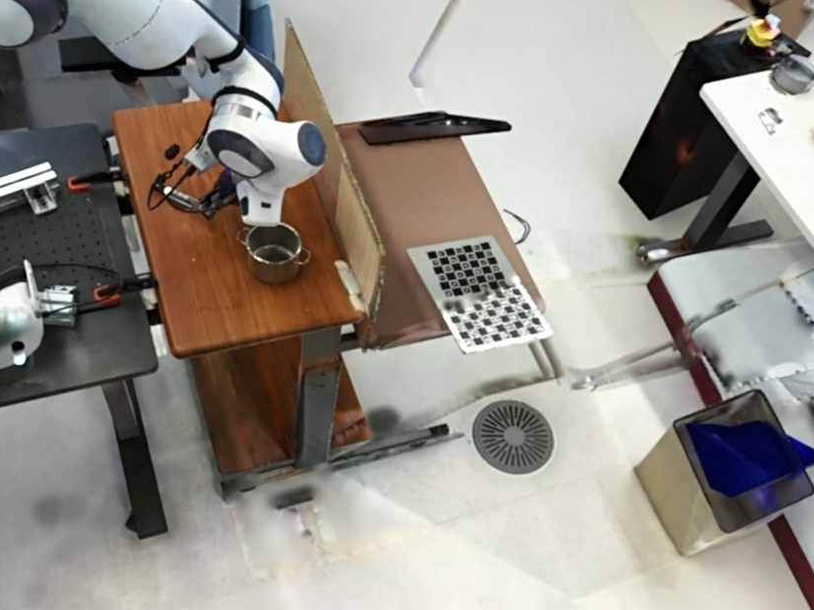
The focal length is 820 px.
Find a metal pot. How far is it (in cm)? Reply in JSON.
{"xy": [282, 268], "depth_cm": 146.8}
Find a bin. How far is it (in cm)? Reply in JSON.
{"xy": [722, 453], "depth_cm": 208.8}
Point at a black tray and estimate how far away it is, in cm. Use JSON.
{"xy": [450, 126], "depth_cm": 193.7}
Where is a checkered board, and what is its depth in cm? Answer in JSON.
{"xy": [488, 314], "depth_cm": 165.0}
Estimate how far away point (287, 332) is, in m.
1.467
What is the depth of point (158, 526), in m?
1.987
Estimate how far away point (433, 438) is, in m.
2.239
